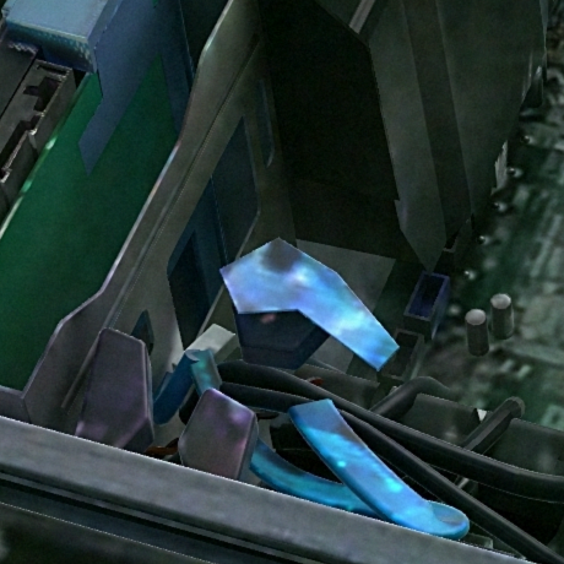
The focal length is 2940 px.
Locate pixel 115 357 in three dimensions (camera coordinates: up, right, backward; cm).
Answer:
(-1.4, -3.1, -55.0)

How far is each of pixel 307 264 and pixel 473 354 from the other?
16.3 centimetres

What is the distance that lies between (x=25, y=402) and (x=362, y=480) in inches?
2.48

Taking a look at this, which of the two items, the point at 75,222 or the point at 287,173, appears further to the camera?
the point at 287,173

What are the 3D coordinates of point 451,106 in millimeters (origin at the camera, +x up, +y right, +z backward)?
(40, 38, -661)

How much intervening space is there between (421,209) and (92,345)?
127 millimetres

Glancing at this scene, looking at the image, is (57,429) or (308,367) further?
(308,367)

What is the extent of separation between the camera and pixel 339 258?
0.731 m

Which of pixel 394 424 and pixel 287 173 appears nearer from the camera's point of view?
pixel 394 424

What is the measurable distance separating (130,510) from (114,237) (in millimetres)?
122

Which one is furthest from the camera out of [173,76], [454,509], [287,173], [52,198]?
[287,173]

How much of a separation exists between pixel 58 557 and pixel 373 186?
17.3cm

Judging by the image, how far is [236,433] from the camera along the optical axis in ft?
1.746

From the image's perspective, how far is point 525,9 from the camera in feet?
2.287

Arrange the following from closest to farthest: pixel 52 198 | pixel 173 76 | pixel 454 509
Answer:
pixel 454 509 < pixel 52 198 < pixel 173 76

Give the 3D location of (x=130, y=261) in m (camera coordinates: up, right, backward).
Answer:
(0.004, -0.029, -0.570)

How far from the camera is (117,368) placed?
54.8 cm

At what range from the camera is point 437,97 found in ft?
2.146

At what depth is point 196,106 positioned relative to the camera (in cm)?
58.4

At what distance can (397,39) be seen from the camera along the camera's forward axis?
627mm

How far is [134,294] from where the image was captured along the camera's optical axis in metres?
0.576

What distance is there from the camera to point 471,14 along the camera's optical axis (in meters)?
0.659
